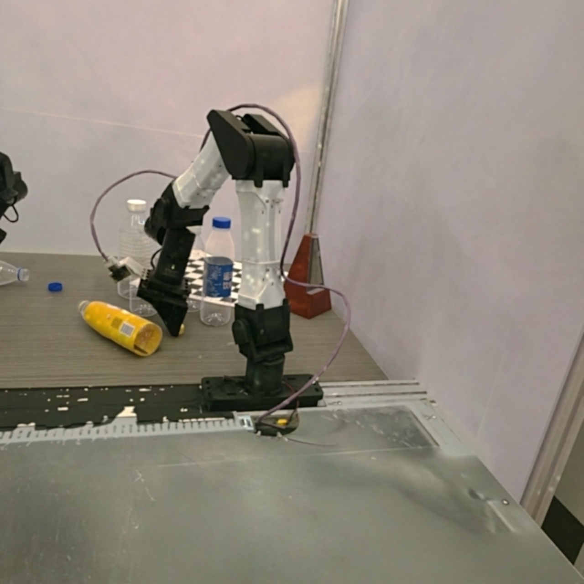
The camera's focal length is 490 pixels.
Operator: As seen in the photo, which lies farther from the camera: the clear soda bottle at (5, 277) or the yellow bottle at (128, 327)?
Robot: The clear soda bottle
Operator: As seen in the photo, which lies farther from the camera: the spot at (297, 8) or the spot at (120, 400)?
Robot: The spot at (297, 8)
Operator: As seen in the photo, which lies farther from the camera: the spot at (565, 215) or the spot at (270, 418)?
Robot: The spot at (270, 418)
